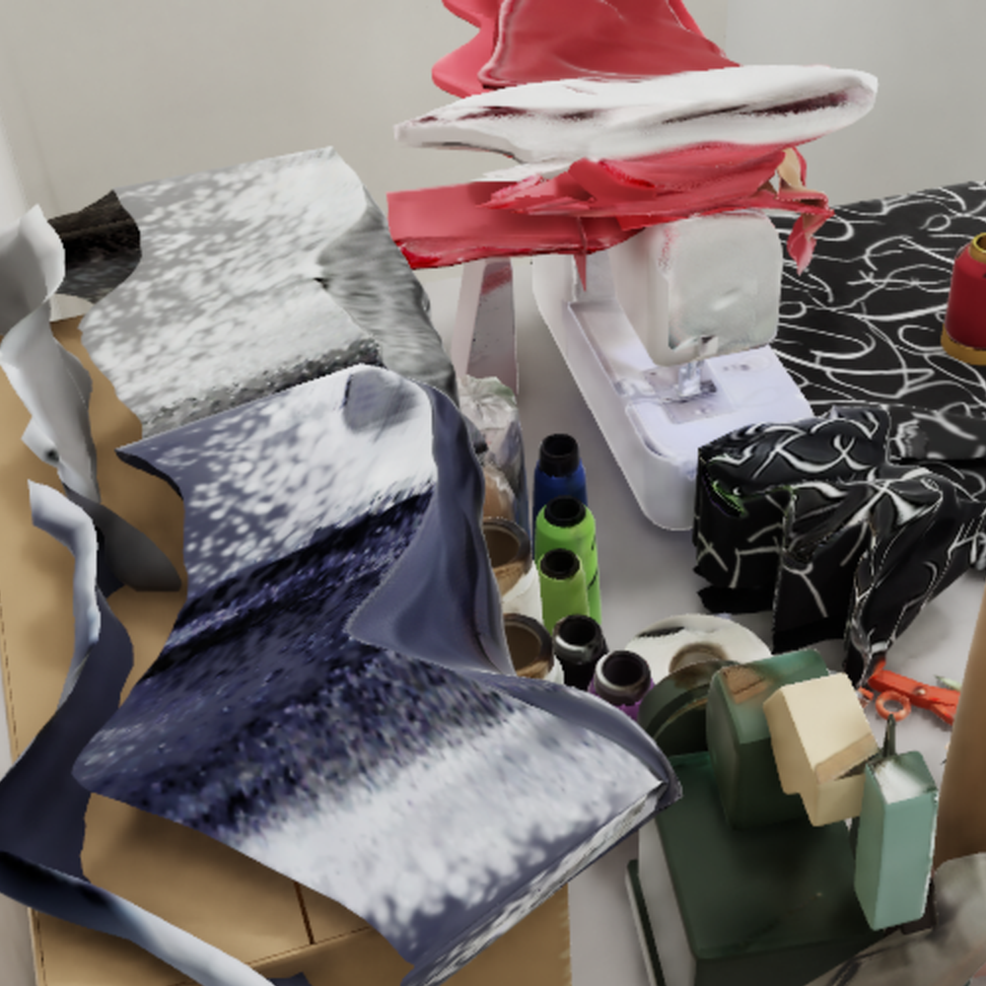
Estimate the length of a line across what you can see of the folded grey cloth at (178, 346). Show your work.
Actual span ~ 20.5 cm
Opposite edges: (25, 444), (386, 215)
Span in pixels = sqrt((386 - 25)**2 + (444 - 215)**2) = 428 px
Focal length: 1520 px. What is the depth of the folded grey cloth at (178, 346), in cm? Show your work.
Depth = focal length * actual span / span in pixels = 1520 * 20.5 / 428 = 72.8 cm
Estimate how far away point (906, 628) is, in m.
1.049
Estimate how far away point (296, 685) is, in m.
0.548
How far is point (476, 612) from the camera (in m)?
0.617
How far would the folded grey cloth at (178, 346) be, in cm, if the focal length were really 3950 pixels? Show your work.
Depth = focal length * actual span / span in pixels = 3950 * 20.5 / 428 = 189.2 cm
